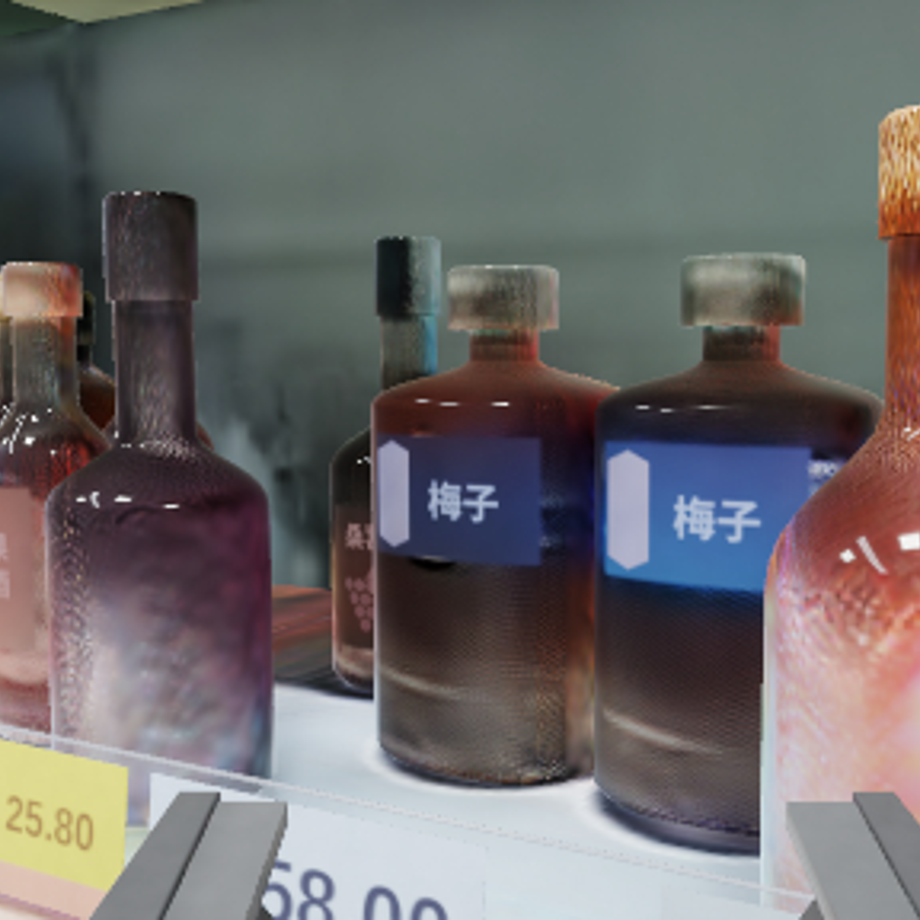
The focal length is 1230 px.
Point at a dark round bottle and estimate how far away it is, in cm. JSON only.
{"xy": [186, 659], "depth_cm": 35.9}
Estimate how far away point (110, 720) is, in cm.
35.7
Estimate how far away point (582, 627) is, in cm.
39.5
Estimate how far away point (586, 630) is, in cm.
39.6
